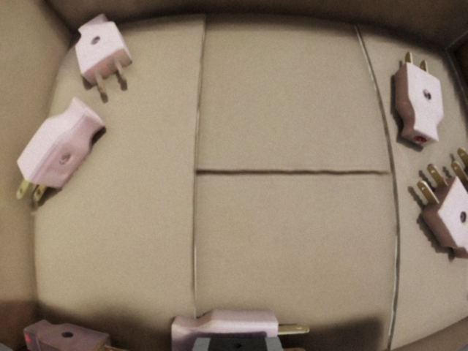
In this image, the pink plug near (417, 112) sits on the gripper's right.
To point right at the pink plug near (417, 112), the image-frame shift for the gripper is up.
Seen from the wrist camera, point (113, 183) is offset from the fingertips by 59 mm left.
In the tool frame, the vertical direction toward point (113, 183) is up.
